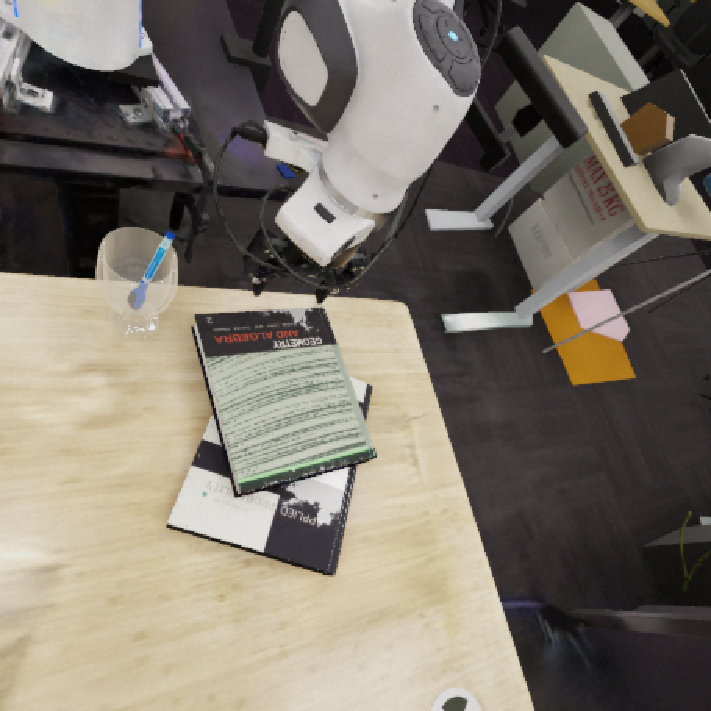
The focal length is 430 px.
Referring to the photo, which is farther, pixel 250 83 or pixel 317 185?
pixel 250 83

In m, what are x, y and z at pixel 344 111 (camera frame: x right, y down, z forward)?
(-0.011, -0.197, 0.371)

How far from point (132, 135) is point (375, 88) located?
1.586ft

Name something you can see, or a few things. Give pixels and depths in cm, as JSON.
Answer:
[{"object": "glass", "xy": [130, 264], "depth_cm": 52.6}]

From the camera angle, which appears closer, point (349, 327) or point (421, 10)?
point (421, 10)

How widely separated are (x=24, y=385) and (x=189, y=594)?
0.31m

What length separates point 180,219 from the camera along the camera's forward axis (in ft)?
2.68

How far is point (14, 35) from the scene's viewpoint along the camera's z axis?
58.1 cm

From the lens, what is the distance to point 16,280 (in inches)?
20.61

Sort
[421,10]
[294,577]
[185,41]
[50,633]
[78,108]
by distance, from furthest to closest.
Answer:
[185,41] > [78,108] > [294,577] > [50,633] > [421,10]

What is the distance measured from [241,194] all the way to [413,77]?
489mm

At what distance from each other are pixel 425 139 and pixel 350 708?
1.975 ft

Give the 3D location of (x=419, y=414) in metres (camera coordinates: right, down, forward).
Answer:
(0.107, 0.106, 0.733)

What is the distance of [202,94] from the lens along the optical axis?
781mm

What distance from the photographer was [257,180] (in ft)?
2.47

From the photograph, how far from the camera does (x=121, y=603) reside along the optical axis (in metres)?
0.42

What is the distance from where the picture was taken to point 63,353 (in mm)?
509

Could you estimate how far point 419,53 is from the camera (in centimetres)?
31.5
